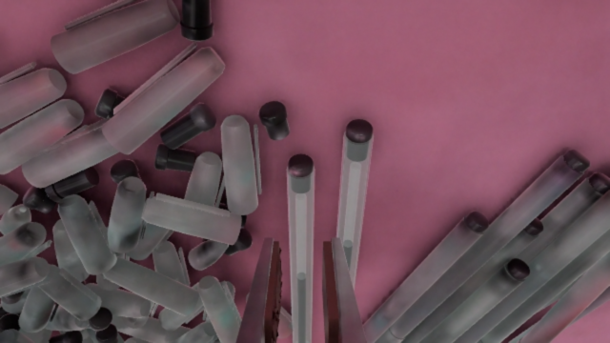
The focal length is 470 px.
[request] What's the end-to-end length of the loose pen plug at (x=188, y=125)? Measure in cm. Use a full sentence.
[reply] Physically, the loose pen plug at (x=188, y=125) is about 1.8 cm in length.
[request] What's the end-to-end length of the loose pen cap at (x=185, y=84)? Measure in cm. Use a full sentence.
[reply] Physically, the loose pen cap at (x=185, y=84) is about 3.8 cm in length.
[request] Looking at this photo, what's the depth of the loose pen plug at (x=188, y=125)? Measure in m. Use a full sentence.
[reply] The loose pen plug at (x=188, y=125) is at a depth of 0.140 m.
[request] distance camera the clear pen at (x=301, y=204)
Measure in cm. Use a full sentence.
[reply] The range from the camera to the clear pen at (x=301, y=204) is 16.2 cm.
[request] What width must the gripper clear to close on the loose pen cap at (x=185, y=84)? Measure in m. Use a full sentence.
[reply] The estimated width of the loose pen cap at (x=185, y=84) is 0.012 m.
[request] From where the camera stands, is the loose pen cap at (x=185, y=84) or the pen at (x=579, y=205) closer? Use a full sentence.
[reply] Of the two, the loose pen cap at (x=185, y=84) and the pen at (x=579, y=205), the one nearest the camera is the loose pen cap.
